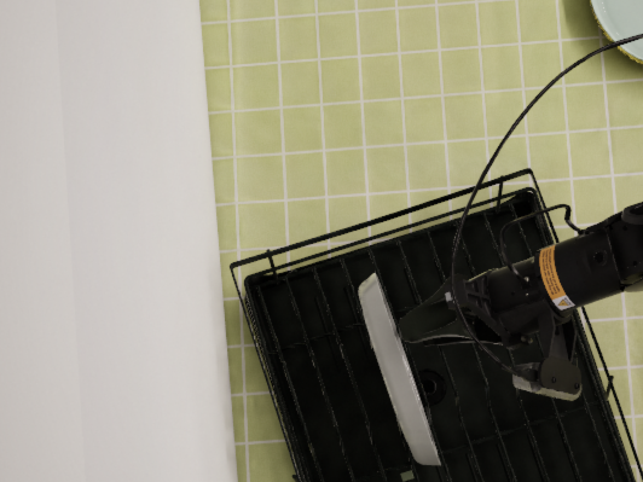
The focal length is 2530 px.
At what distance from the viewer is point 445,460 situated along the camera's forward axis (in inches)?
92.27

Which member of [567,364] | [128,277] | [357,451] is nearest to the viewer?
[128,277]

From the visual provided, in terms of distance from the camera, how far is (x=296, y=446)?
233.6 cm

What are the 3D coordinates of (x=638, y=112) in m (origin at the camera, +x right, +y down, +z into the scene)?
(0.306, -0.123, 2.435)

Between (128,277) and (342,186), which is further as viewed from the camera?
(342,186)

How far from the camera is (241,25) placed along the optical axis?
249.3 cm

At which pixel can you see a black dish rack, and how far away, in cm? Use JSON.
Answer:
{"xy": [299, 460], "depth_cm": 229.1}

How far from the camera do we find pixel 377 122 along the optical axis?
2.45 metres

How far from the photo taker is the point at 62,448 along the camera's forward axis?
1386 mm

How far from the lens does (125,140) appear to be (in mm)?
1805

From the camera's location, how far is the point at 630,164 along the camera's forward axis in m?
2.42

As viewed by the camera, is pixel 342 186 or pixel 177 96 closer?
pixel 177 96

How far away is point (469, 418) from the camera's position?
2353 mm

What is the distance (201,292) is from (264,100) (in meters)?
0.31

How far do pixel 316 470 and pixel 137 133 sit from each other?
1.873 ft

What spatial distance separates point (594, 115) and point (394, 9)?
0.22 m

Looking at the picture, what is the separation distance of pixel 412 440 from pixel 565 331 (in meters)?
0.18

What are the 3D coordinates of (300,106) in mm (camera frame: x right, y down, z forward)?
(-21, -131, 2465)
